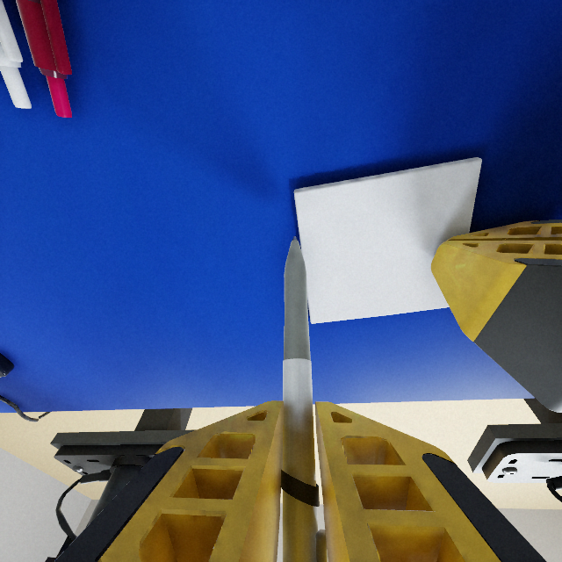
the white square at (374, 256) observed depth: 13.1cm
distance from camera to the red pen at (48, 40): 8.5cm
the surface at (133, 81) z distance from camera: 9.8cm
which farther the surface at (286, 264) vs the surface at (154, 229): the surface at (154, 229)
Euclidean the red pen at (48, 40)–the surface at (77, 467): 40.3cm
the surface at (339, 268) depth: 13.6cm
closer to camera (the surface at (77, 467) vs the surface at (533, 242)): the surface at (533, 242)
